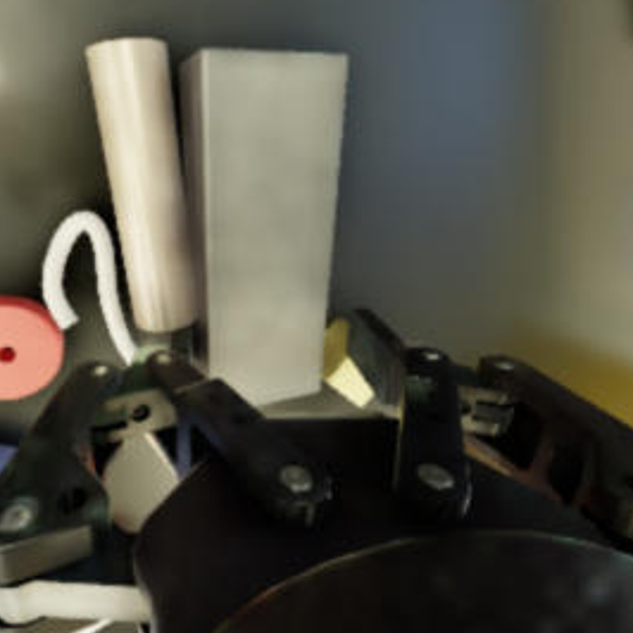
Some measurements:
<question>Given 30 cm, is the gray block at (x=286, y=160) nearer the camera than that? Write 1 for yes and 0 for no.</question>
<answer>1</answer>
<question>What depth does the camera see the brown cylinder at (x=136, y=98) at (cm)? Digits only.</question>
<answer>10.1</answer>
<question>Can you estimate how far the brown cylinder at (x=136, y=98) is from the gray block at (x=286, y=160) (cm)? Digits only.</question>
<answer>5.0</answer>
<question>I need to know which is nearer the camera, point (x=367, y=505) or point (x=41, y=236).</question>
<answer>point (x=367, y=505)</answer>
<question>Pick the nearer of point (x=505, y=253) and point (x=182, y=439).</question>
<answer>point (x=182, y=439)</answer>
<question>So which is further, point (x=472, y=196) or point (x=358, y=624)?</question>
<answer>point (x=472, y=196)</answer>
